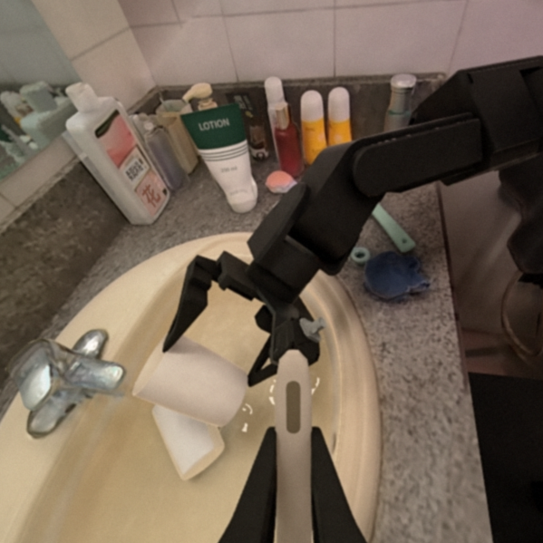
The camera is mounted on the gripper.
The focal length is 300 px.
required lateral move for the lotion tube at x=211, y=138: Left.
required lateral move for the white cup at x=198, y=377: Left.
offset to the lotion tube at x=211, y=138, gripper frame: Left 5.2 inches, up 2.7 inches, forward 16.6 inches.
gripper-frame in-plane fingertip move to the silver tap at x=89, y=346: Left 10.9 inches, down 7.3 inches.
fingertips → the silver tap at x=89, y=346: 16.3 inches.
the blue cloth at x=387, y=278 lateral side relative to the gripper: Right.
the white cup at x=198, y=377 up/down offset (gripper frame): Down 4.9 inches.
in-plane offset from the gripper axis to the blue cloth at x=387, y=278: Right 4.9 inches, down 4.1 inches.
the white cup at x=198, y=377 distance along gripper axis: 5.4 inches.
